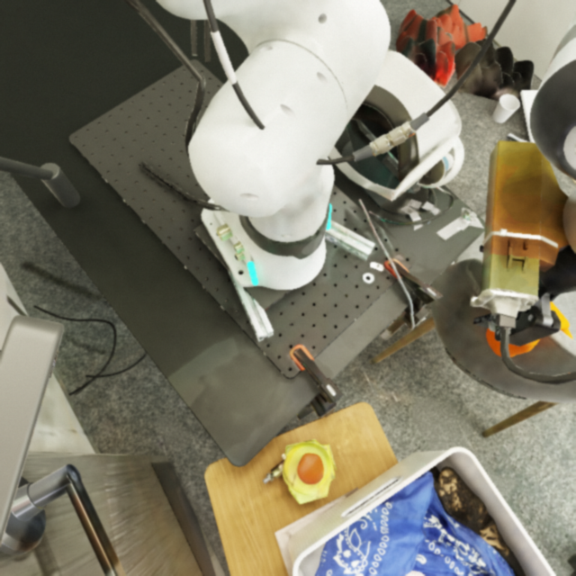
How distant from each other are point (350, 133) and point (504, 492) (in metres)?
1.228

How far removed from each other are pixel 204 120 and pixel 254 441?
472 millimetres

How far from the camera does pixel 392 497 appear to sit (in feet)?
2.035

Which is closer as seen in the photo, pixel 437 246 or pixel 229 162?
pixel 229 162

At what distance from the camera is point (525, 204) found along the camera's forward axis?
0.340 metres

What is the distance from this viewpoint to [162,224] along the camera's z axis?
75.9 cm

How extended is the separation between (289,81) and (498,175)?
0.183 meters

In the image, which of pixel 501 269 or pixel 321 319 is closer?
pixel 501 269

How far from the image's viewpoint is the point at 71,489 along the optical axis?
45.5 centimetres

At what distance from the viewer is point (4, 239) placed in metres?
1.593

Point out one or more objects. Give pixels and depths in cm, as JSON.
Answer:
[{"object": "clamp", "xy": [324, 383], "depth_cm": 64.5}, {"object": "silver aluminium profile", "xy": [358, 244], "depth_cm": 73.5}, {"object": "white plastic storage bin", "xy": [334, 519], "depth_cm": 62.6}]

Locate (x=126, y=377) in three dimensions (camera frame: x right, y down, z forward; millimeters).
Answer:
(-528, 293, 1429)

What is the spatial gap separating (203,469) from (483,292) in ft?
4.026

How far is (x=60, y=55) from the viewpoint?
2.951 feet

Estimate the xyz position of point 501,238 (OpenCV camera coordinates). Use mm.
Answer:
(163, -38, 334)

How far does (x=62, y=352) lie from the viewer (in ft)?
4.750

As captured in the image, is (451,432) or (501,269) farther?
(451,432)

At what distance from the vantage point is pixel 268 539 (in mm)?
696
